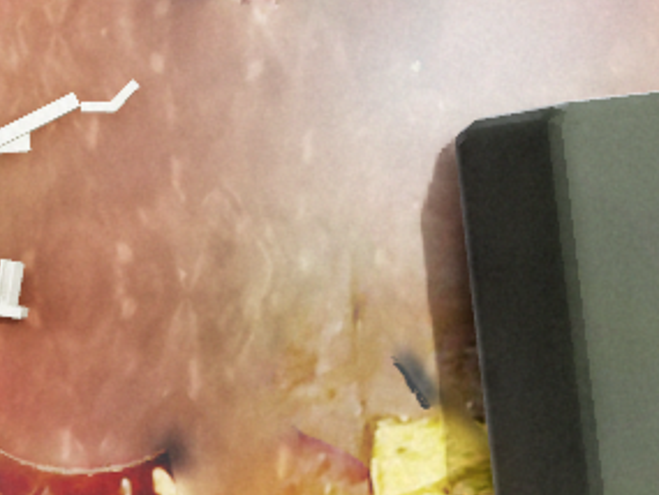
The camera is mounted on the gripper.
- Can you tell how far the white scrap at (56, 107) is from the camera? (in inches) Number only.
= 8.9
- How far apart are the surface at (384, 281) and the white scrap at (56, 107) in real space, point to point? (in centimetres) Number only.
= 12.8
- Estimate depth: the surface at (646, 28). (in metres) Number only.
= 0.263
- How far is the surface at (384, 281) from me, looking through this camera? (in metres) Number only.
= 0.243
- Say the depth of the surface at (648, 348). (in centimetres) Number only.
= 19.4
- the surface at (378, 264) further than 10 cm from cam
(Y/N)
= Y
